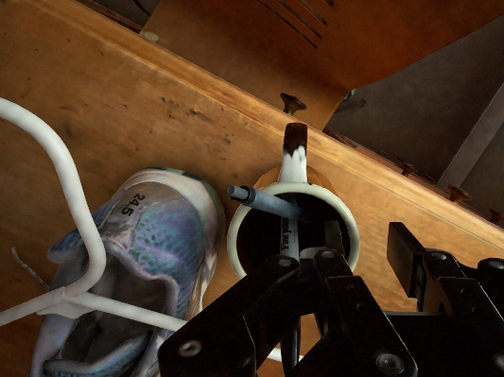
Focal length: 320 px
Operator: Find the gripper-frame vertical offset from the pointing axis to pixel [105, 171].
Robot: up 17 mm
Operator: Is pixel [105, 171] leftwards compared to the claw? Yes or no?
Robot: yes
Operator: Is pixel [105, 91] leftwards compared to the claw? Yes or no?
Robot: yes
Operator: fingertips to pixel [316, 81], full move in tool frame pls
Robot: left 4 mm, up 102 mm, forward 422 mm
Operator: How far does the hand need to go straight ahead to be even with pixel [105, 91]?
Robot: approx. 89 mm
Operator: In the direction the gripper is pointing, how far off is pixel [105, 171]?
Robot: approx. 89 mm
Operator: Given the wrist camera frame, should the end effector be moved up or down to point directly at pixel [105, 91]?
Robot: up
